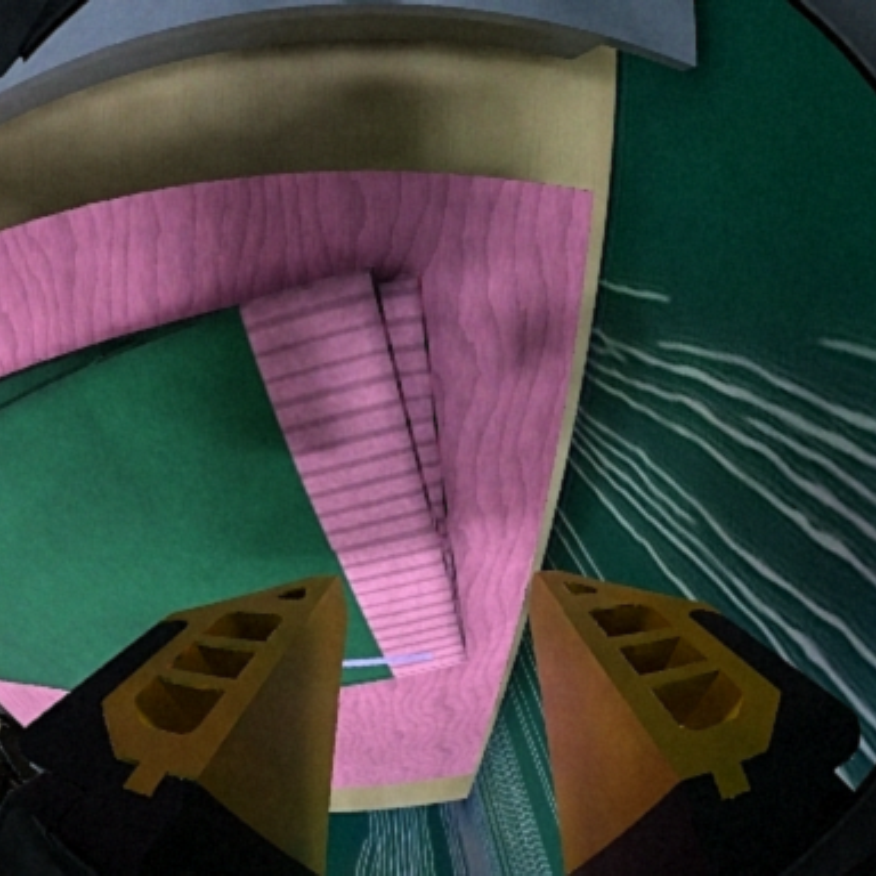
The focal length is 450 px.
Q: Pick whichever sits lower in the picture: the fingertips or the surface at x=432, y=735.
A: the surface at x=432, y=735
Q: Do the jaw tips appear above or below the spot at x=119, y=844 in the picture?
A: above
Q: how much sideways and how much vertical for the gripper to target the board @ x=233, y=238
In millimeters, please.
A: 47 mm to the left / 73 mm up
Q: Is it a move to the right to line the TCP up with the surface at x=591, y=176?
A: yes
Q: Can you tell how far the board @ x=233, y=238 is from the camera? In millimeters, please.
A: approximately 92 mm
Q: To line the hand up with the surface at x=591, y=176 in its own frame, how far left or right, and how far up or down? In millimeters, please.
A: 68 mm to the right / 99 mm up
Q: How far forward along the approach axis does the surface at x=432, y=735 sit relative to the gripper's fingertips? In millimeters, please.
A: approximately 56 mm
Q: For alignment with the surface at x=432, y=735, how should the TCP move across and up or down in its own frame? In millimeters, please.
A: 3 mm to the left / 184 mm down
